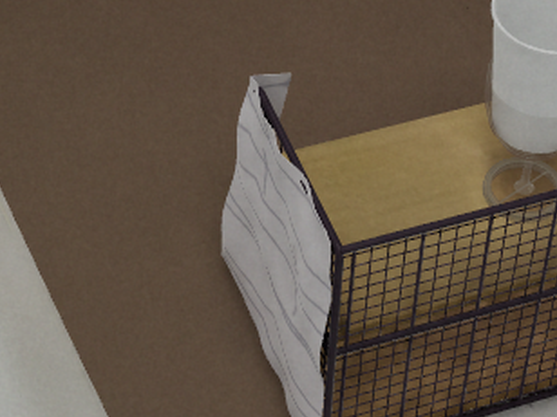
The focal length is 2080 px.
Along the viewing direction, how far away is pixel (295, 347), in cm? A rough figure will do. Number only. 139
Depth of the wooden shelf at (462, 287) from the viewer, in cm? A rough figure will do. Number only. 135
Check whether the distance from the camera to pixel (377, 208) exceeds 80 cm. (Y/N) Y
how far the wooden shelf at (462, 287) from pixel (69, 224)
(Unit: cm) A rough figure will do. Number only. 35
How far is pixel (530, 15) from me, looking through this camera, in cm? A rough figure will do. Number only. 133
